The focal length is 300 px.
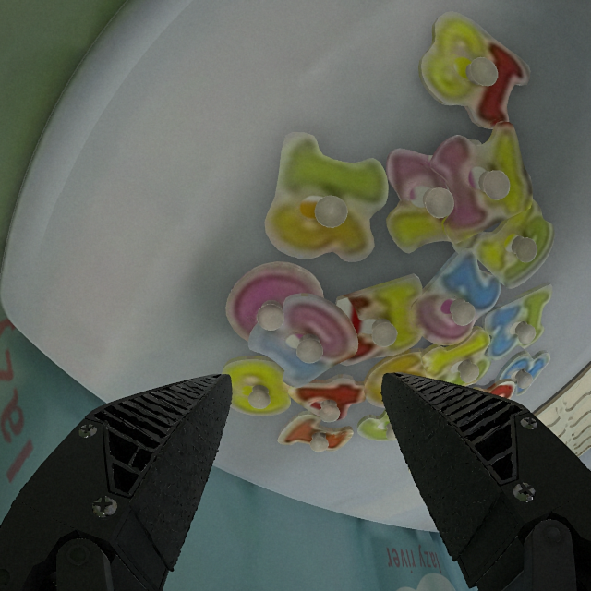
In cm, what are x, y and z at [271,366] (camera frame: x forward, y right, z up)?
(14.6, -1.2, -3.5)

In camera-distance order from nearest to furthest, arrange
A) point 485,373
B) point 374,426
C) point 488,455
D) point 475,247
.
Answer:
point 488,455
point 475,247
point 485,373
point 374,426

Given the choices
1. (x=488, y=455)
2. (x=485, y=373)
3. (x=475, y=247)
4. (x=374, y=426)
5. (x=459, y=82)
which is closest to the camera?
(x=488, y=455)

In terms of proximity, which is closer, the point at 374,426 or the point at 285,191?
the point at 285,191

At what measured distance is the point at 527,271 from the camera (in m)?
0.117

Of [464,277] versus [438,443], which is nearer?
[438,443]

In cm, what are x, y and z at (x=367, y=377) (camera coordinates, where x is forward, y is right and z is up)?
(15.0, 3.8, -4.3)

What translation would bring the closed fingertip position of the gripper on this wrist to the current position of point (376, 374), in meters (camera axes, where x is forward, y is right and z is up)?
(0.037, 0.038, -0.009)

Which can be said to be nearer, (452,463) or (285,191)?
(452,463)

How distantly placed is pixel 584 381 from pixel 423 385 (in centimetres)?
23.6

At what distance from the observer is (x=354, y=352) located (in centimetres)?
13.6

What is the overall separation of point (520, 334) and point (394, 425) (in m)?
0.100

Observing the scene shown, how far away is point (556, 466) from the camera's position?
36 mm

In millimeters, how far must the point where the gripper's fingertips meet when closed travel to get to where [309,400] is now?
55

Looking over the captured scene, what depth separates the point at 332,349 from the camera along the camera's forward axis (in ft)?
0.444

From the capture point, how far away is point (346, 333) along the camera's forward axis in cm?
13.1

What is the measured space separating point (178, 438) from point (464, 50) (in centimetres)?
15.5

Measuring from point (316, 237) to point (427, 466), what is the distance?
0.088 metres

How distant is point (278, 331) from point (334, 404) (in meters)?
0.059

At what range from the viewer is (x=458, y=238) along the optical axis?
0.107 metres

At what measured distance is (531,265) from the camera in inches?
4.53

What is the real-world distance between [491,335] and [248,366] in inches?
5.19

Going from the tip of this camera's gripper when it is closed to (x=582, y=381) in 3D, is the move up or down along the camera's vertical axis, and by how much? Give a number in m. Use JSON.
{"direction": "down", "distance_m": 0.044}

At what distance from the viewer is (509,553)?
0.089 ft

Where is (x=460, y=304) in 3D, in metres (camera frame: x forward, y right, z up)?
(0.120, 0.074, -0.004)

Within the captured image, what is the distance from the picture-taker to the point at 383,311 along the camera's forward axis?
129mm

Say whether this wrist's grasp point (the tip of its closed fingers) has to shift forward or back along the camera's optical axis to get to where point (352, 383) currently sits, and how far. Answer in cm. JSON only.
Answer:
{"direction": "forward", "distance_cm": 4.1}
